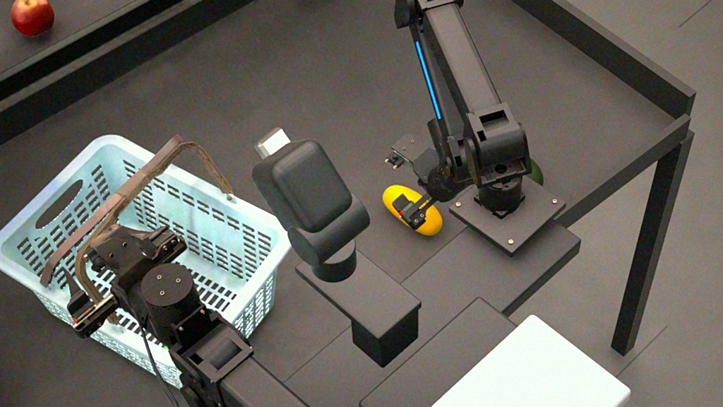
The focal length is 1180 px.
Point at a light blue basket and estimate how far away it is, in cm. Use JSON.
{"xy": [97, 150], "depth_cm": 194.0}
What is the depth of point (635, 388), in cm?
275.2
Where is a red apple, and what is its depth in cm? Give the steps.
Location: (27, 15)
Endpoints: (11, 18), (54, 18)
Size in the image = 54 − 11 = 43 px
Real size ≈ 8.0 cm
Depth = focal length × real size ÷ size in the image = 1180 × 8.0 ÷ 43 = 219.5 cm
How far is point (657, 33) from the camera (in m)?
3.47
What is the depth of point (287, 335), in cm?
193.9
